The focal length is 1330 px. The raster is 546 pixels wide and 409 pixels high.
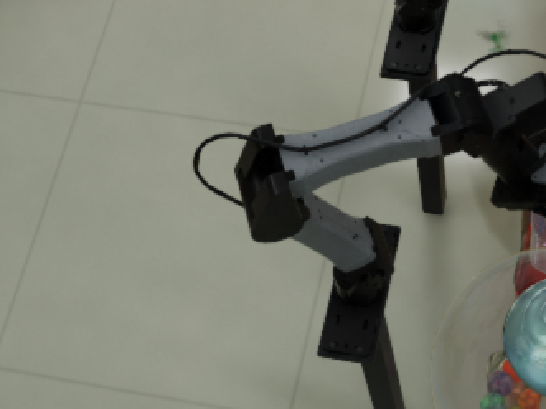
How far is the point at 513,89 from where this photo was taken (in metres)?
1.533

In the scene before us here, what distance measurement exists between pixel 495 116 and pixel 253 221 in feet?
1.009

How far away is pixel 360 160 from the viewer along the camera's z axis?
4.970 ft

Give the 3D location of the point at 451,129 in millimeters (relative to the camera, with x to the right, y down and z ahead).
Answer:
(201, -84, 1491)

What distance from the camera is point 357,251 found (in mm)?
1735

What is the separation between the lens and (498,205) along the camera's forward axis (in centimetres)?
163.8

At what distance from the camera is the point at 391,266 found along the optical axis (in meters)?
1.784

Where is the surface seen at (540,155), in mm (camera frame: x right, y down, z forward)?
(327, -59, 1616)

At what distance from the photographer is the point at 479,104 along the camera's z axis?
1.505 meters

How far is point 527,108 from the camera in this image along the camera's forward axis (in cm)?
151.7

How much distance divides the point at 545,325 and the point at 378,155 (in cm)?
28.6

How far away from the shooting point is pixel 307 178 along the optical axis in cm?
151.0

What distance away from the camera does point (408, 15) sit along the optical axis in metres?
2.007

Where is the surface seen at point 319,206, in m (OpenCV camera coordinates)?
(0.057, 0.003, 1.649)
